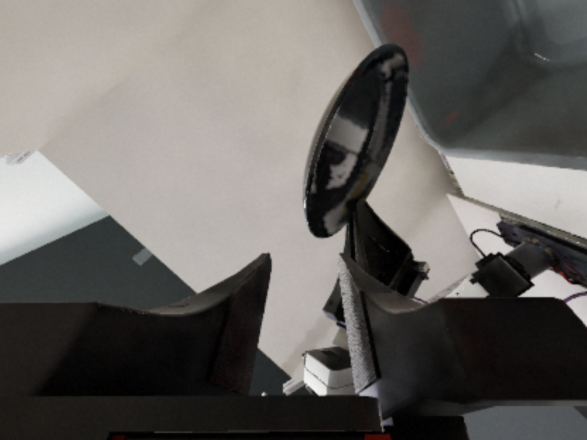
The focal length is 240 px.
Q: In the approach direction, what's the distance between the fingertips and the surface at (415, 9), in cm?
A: 28.9cm.
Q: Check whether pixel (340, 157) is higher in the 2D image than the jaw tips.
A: Yes.
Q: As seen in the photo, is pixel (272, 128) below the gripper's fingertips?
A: No.
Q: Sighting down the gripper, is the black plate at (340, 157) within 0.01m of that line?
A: No.
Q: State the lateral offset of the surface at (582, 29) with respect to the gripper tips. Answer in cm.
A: Right 28.0cm.
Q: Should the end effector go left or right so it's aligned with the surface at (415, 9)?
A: Right.
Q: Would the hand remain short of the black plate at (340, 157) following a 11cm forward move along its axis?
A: No.
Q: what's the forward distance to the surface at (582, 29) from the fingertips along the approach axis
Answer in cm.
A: 22.3cm.
